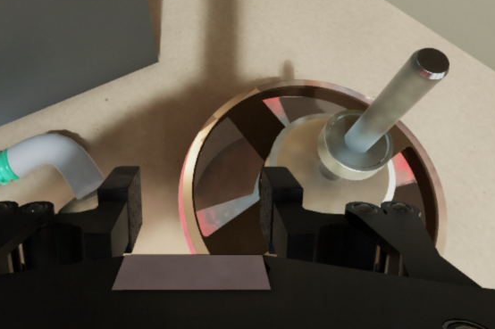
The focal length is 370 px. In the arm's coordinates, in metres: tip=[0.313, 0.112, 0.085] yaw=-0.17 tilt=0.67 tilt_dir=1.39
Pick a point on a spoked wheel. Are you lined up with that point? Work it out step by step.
Spoked wheel: at (358, 147)
Spot straight below the gripper: (201, 242)
Offset right in the picture ≈ 0.057 m
Offset up in the picture ≈ 0.023 m
Picture right, in the arm's axes = (cos(yaw), sin(yaw)) = (cos(-0.17), sin(-0.17)) = (0.986, -0.169)
Picture up, in the arm's axes = (-sin(yaw), cos(yaw)) = (0.169, 0.986)
Move = offset right × picture right + offset up × picture up = 0.057 × (0.986, -0.169) + 0.023 × (0.169, 0.986) = (0.060, 0.013) m
Goal = tip + move = (0.313, 0.112) + (0.060, 0.013) = (0.373, 0.125) m
Length of the move = √(0.060² + 0.013²) = 0.061 m
Lined up (within 0.02 m)? 0.061 ≥ 0.02, so no
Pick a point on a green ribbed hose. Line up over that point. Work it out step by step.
Green ribbed hose: at (21, 156)
Spot straight below the gripper: (201, 242)
Offset right in the picture ≈ -0.128 m
Offset up in the picture ≈ 0.067 m
Picture right, in the arm's axes = (cos(yaw), sin(yaw)) = (cos(-0.17), sin(-0.17)) = (0.986, -0.169)
Picture up, in the arm's axes = (-sin(yaw), cos(yaw)) = (0.169, 0.986)
Move = offset right × picture right + offset up × picture up = -0.128 × (0.986, -0.169) + 0.067 × (0.169, 0.986) = (-0.115, 0.088) m
Goal = tip + move = (0.313, 0.112) + (-0.115, 0.088) = (0.198, 0.200) m
Length of the move = √((-0.115)² + 0.088²) = 0.145 m
Lined up to begin with (within 0.02 m)? 0.145 ≥ 0.02, so no
